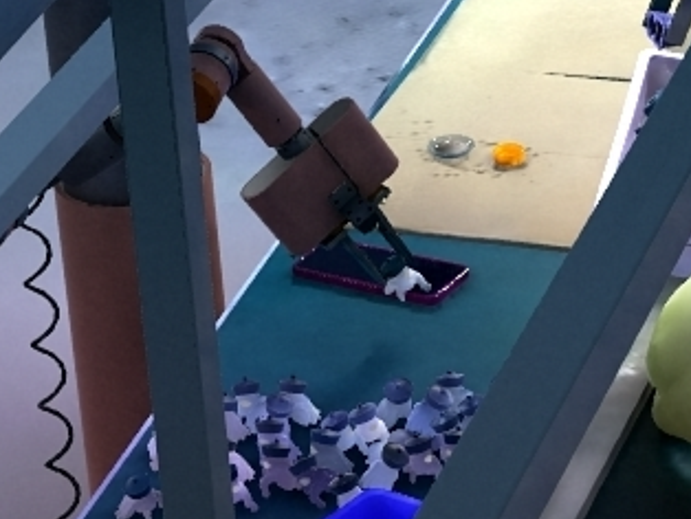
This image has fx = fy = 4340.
From the camera, how far is the spot at (190,214) in m? Just the number. -> 2.96
Quick one: depth of the spot at (236,489) in m? Just the number. -> 4.09
When you look at this photo, can you tell me which of the two, the spot at (170,78) or the spot at (403,322), is positioned farther away from the camera that took it? -> spot at (403,322)
Check whether the distance from the camera to the spot at (293,495) exceeds 2m. Yes or no? -> yes
Quick one: depth of the spot at (141,418) in m? Just the number. -> 4.85
What's the straight distance from the spot at (236,489) over to the spot at (190,214) in m? Just the number. -> 1.15
